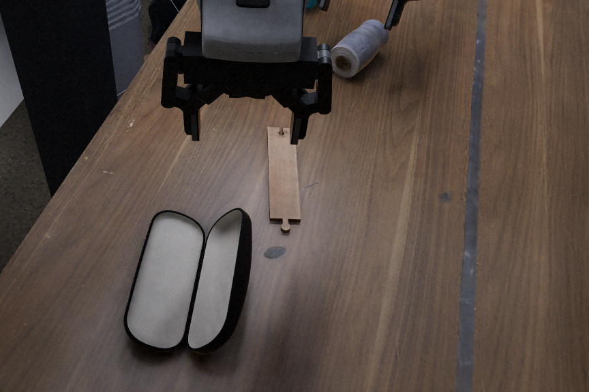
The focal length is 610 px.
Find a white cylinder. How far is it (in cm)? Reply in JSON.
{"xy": [354, 51], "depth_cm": 85.0}
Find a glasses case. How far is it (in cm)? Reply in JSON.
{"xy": [157, 271], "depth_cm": 63.5}
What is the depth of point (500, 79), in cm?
92.1
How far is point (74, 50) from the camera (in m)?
1.144
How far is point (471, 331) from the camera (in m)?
0.639
